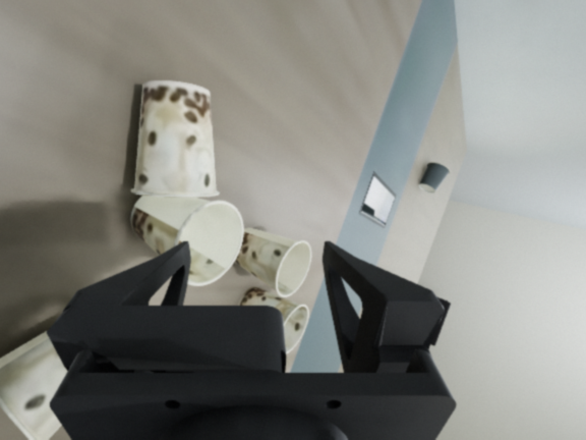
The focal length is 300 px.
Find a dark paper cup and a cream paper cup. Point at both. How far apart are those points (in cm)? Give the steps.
Dark paper cup: pixel (432, 183), depth ~ 109.1 cm
Cream paper cup: pixel (177, 104), depth ~ 23.9 cm
Offset in the image plane ~ 69.4 cm
Depth offset = 109.1 - 23.9 = 85.2 cm
Total distance = sqrt(offset in the image plane**2 + depth offset**2) = sqrt(69.4**2 + 85.2**2) = 109.9 cm
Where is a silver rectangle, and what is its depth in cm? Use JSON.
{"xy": [384, 198], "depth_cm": 86.9}
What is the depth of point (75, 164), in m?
0.25
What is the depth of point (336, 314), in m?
0.15
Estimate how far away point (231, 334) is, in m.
0.09
